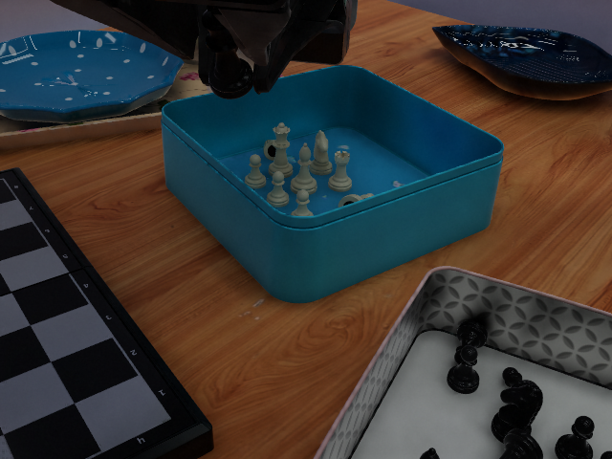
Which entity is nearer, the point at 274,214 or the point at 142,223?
the point at 274,214

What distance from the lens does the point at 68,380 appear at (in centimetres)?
32.0

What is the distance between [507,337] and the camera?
358 mm

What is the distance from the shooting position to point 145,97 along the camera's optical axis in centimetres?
57.2

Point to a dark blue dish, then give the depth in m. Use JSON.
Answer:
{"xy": [548, 54], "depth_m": 0.755}

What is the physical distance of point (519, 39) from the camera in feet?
2.504

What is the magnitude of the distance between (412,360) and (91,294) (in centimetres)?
18.1

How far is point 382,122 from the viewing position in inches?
21.92

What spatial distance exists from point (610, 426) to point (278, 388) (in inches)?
6.42

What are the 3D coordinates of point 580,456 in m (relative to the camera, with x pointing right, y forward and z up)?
(0.124, 0.301, -0.102)

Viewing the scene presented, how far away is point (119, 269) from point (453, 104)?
38.0 cm

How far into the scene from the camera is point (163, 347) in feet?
1.196

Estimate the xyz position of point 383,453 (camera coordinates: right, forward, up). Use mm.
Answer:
(36, 306, -103)

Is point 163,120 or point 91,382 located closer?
point 91,382

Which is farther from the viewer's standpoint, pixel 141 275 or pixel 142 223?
pixel 142 223

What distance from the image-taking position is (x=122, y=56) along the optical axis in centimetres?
67.8

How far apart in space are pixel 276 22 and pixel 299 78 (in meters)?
0.347

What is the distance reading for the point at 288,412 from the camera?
1.085 feet
